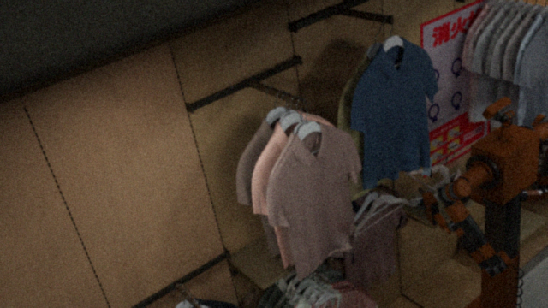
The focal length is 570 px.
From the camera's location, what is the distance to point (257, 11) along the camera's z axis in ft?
7.955

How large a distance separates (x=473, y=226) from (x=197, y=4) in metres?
1.522

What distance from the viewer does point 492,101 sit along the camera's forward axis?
3363mm

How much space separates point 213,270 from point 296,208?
659 mm

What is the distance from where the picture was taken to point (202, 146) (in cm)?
247.2

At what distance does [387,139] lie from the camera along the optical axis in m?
2.637

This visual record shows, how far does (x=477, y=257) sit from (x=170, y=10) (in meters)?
1.714

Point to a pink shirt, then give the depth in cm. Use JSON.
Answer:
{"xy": [316, 204], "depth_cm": 241.5}

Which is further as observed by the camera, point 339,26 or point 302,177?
point 339,26

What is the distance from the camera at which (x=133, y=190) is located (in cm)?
233.3

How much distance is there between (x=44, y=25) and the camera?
80.56 inches

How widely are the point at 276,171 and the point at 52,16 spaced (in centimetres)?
100.1

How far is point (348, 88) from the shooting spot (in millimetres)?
2456

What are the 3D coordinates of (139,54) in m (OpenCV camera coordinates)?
(-0.514, -0.380, 2.162)

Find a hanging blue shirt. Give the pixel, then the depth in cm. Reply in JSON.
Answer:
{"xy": [380, 101], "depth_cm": 252.2}

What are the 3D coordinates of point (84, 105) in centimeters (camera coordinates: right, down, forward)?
(-70.1, -17.9, 209.7)

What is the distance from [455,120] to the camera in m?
3.564

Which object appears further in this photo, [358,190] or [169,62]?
[358,190]

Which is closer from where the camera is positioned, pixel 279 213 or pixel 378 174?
pixel 279 213
